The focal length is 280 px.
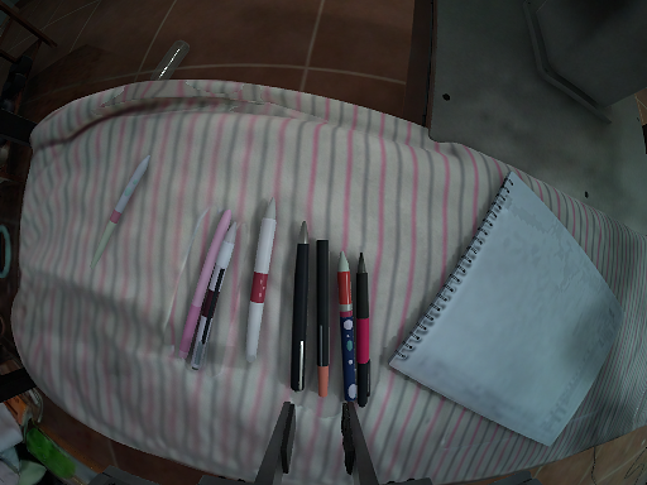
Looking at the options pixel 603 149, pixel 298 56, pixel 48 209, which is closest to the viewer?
pixel 48 209

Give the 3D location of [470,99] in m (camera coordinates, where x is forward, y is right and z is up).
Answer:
(0.259, 0.169, 0.165)

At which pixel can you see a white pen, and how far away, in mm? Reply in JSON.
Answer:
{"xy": [224, 255], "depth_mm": 213}

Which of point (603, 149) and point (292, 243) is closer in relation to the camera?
point (292, 243)

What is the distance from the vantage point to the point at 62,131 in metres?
0.198

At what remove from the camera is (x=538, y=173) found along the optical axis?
258 mm

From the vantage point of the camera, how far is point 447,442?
220mm

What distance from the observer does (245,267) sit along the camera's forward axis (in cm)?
22.3

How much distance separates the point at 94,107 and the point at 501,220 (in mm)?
423

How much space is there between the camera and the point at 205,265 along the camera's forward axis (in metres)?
0.214

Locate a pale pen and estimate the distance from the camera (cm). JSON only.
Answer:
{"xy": [102, 245], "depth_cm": 21.5}

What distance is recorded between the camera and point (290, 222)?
22.5 cm

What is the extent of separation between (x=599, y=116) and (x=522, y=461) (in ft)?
1.737

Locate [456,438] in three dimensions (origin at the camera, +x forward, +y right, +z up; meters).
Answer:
(0.220, 0.141, -0.208)

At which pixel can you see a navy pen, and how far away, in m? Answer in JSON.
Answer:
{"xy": [346, 336], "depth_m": 0.211}

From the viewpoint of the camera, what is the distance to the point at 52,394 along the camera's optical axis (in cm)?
18.6

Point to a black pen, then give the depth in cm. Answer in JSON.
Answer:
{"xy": [324, 365], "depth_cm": 21.1}

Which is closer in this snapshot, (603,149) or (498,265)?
(498,265)

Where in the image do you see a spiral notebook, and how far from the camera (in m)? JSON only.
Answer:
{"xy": [479, 345], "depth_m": 0.215}

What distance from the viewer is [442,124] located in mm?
259

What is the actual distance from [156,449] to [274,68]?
880mm

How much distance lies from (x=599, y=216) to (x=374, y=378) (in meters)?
0.341
